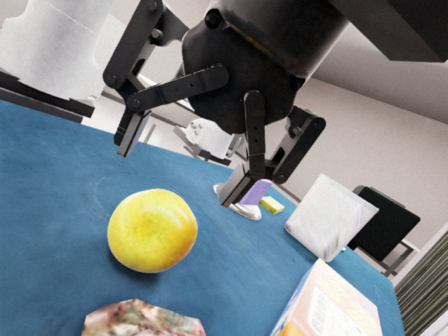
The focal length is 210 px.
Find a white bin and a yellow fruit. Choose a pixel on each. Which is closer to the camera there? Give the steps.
White bin: at (315, 229), depth ≈ 49.0 cm
Yellow fruit: at (171, 231), depth ≈ 16.6 cm
Compare the depths: 16.6 < 49.0
Closer to the camera: yellow fruit
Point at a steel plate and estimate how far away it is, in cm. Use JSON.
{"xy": [255, 213], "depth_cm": 47.8}
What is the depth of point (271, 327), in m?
0.223
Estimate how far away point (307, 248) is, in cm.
50.3
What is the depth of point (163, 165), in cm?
45.4
